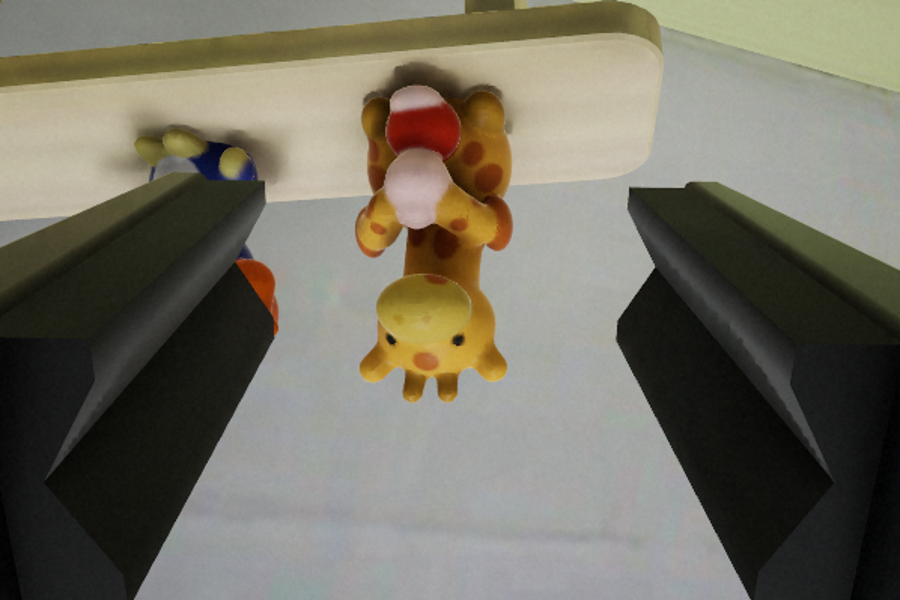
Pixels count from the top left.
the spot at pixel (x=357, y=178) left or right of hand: left
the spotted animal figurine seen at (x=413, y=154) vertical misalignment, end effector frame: up by 1 cm
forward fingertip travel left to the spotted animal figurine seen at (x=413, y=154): 3 cm
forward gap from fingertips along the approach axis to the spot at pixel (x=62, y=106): 5 cm
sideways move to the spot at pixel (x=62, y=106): left by 7 cm
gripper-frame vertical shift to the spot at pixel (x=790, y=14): up by 3 cm
